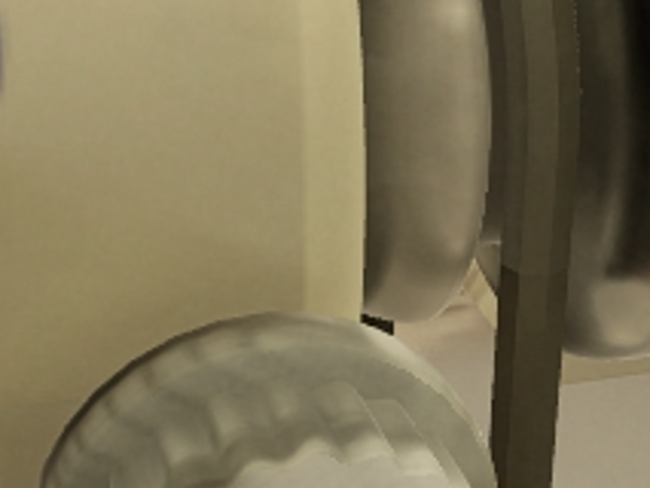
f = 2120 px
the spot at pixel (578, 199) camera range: 29.6 centimetres.
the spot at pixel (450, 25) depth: 27.7 centimetres.
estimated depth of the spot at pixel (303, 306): 27.6 centimetres.
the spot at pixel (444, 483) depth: 25.4 centimetres.
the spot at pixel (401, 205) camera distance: 28.5 centimetres.
